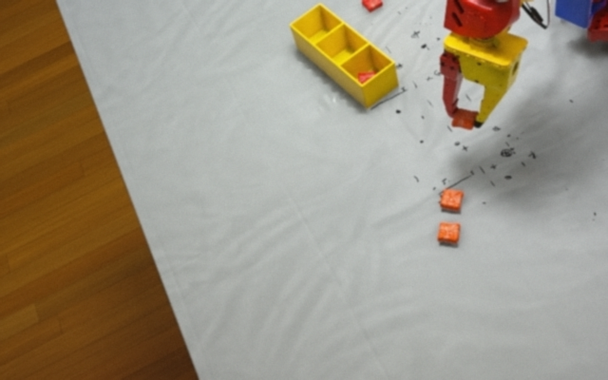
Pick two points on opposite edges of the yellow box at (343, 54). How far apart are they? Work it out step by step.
Real size ≈ 6.0 cm
Endpoints: (327, 74), (360, 36)
Size in pixels = √((360 − 327)² + (74 − 36)²) = 50 px
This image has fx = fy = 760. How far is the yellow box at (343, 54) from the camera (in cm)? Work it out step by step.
Distance from the camera = focal length × real size ÷ size in pixels = 760 × 6.0 ÷ 50 = 91.2 cm
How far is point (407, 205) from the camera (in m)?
0.79
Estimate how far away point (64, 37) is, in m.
2.24
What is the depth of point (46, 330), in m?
1.70
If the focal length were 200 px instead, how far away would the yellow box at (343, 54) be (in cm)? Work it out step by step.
Distance from the camera = focal length × real size ÷ size in pixels = 200 × 6.0 ÷ 50 = 24.0 cm
